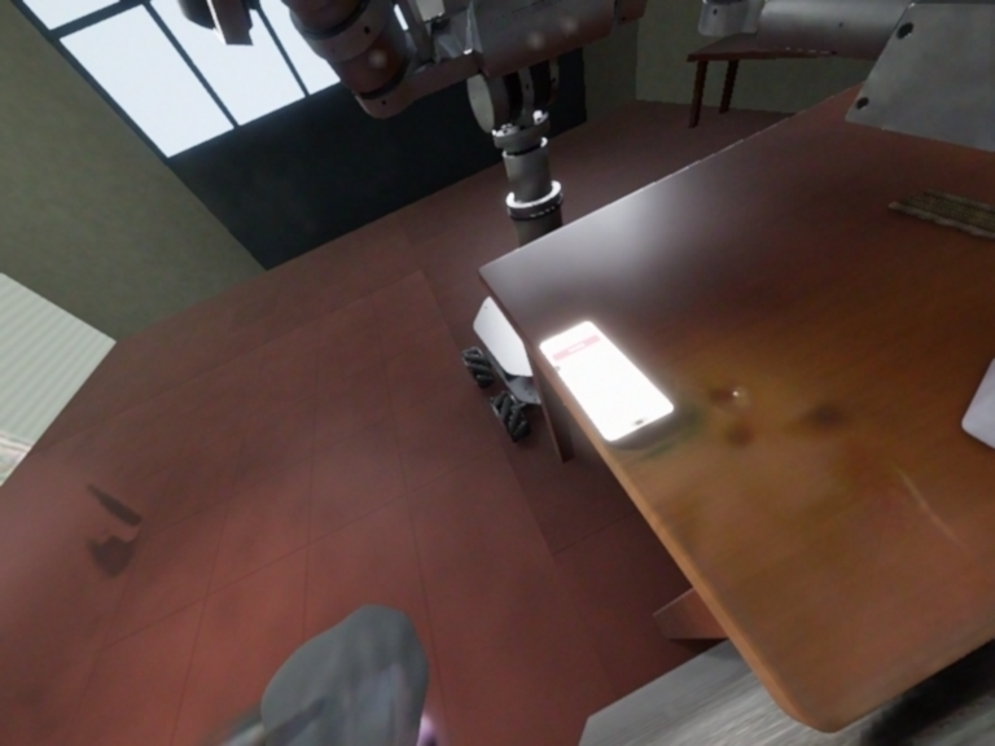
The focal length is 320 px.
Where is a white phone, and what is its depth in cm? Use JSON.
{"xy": [604, 367], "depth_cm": 34.5}
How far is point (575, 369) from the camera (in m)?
0.354
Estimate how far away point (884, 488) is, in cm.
22.5
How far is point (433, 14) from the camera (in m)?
0.499
